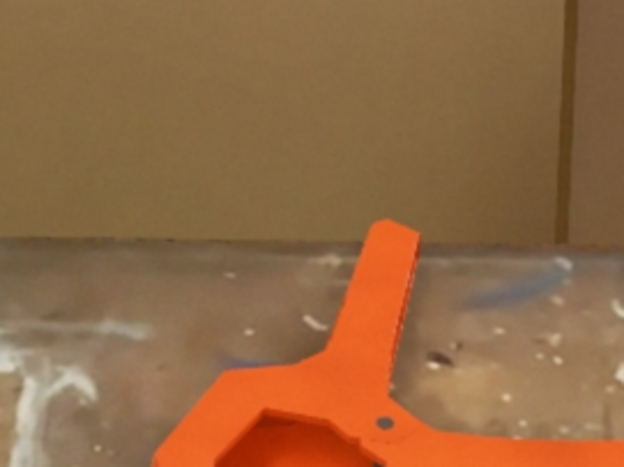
Can you tell me whether the orange spring clamp at column 362, row 449 or the point at column 164, row 90 is closer to the camera?
[1] the orange spring clamp at column 362, row 449
[2] the point at column 164, row 90
1
the camera and the point at column 450, row 201 less than 1 m apart?
[1] No
[2] Yes
1
Report the point-to-point distance between the point at column 164, row 90 and the orange spring clamp at column 362, row 449.
[1] 1.02 m
[2] 0.59 m
[3] 0.34 m
1
Estimate how far from the lens the point at column 503, row 67 is.
[1] 1.09 m
[2] 2.41 m
[3] 5.28 m
2
How far from the camera would you say the point at column 24, row 49 is?
[1] 3.60 m
[2] 2.39 m
2
